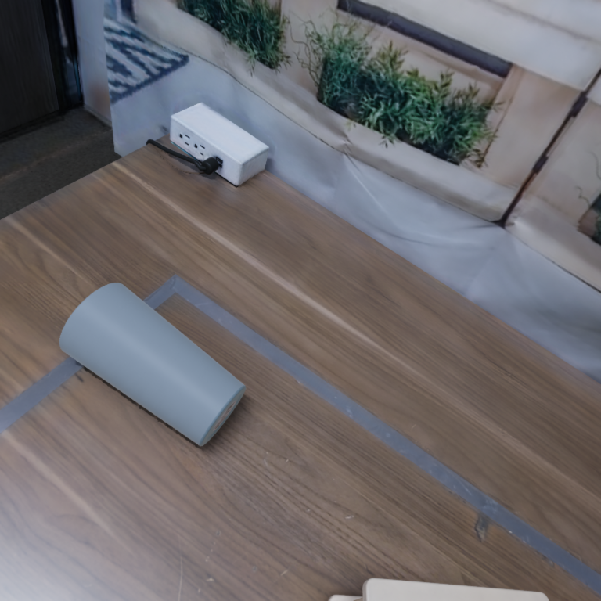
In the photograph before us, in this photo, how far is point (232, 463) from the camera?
0.493m

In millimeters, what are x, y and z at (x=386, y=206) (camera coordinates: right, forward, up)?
(125, 701, 135)

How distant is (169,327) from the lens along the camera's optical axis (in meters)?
0.487

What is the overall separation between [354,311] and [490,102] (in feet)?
0.967

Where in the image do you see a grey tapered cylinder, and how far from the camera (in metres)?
(185, 386), 0.452 metres

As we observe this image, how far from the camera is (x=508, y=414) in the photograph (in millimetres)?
609

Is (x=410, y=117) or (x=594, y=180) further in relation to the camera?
(x=410, y=117)

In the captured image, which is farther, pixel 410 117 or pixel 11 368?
pixel 410 117

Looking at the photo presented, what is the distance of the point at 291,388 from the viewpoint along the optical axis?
0.560 metres

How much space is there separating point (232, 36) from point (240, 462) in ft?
1.917

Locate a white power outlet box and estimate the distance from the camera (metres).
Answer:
[235, 149], 0.721 metres

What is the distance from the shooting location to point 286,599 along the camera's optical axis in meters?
0.434

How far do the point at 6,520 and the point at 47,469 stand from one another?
1.94 inches

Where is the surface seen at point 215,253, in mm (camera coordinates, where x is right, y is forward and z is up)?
(-114, 653, 63)

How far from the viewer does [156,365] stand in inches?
17.90

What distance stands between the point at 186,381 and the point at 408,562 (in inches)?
11.00

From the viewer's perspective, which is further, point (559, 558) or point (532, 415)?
point (532, 415)

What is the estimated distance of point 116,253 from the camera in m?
0.615

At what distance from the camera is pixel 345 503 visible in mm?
496
